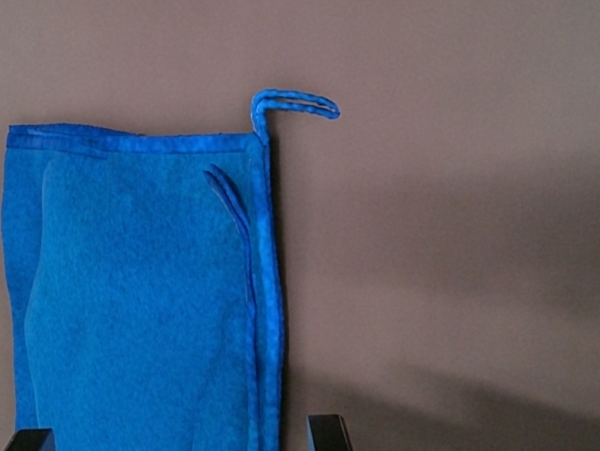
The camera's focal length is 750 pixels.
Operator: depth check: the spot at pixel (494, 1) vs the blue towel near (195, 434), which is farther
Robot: Looks like the blue towel near (195, 434).
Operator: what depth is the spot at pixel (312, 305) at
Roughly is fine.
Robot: It's 9 inches away.
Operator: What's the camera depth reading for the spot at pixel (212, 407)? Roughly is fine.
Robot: It's 10 inches away.
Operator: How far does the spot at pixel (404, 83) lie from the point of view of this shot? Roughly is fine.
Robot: The depth is 8 inches.
